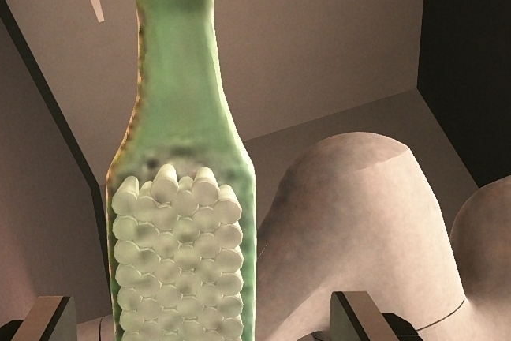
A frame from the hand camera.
The lateral shift required before the jaws line up with the spot at x=221, y=112 is 0.4 centimeters right.
The spot at x=445, y=312 is positioned to the gripper's right.
The side-to-side move that centers the gripper on the spot at x=337, y=166 is 8.7 centimeters right.
